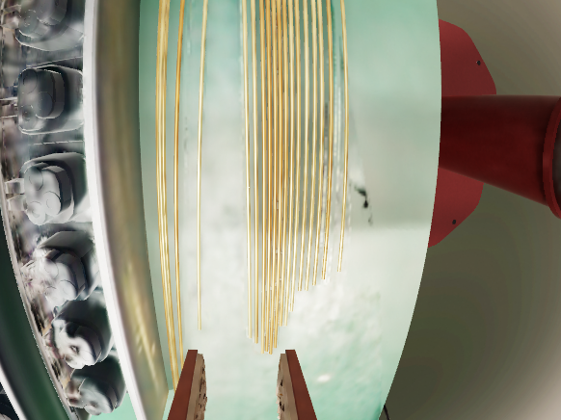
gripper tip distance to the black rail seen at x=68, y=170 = 11 cm
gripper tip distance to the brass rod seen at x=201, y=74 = 15 cm
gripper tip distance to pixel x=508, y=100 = 42 cm
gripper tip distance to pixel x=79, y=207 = 10 cm
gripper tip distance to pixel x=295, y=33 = 17 cm
